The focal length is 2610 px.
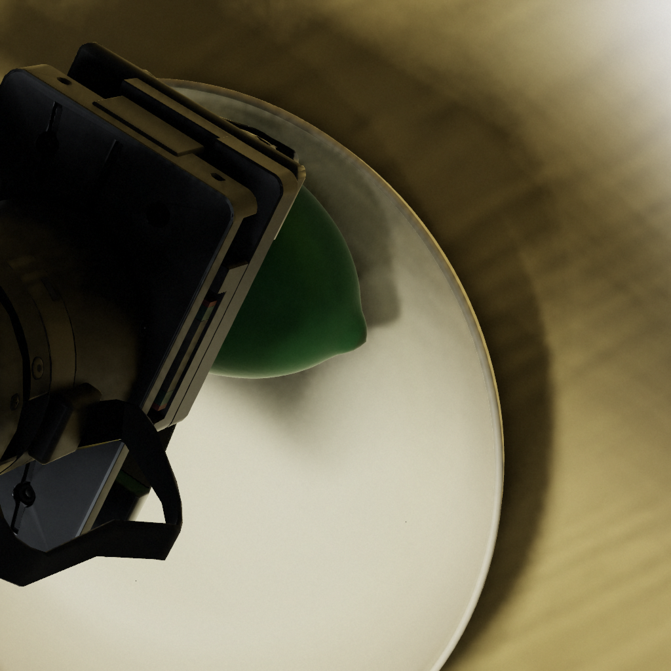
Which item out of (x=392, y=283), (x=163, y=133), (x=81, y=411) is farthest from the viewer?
(x=392, y=283)

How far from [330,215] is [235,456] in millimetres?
76

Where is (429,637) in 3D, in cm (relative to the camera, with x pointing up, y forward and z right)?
(-8.0, 69.2, 2.5)

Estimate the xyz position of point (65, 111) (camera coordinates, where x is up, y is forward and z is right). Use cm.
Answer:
(5.0, 58.1, -6.0)

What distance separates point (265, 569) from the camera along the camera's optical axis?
28.59 inches

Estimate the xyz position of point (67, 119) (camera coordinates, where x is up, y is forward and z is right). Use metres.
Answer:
(0.048, 0.581, -0.060)

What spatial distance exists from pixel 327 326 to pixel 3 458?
0.465ft

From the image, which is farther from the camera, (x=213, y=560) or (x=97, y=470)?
(x=213, y=560)

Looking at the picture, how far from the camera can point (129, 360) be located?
0.577 meters

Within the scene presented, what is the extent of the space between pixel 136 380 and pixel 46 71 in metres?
0.073

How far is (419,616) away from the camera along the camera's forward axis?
2.295ft

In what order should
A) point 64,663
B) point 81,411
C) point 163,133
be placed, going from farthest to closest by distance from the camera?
1. point 64,663
2. point 163,133
3. point 81,411

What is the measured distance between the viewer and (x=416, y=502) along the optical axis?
0.703 meters

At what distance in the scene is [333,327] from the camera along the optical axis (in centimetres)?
66.8

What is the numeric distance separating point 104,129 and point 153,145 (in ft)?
0.037

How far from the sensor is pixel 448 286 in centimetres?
67.1

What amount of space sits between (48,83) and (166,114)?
0.099 feet

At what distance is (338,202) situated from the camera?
69.3 centimetres

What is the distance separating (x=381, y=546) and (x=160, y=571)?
0.069 m

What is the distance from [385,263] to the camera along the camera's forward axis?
692mm

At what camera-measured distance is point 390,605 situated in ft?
2.323

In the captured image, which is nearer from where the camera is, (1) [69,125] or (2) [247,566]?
(1) [69,125]
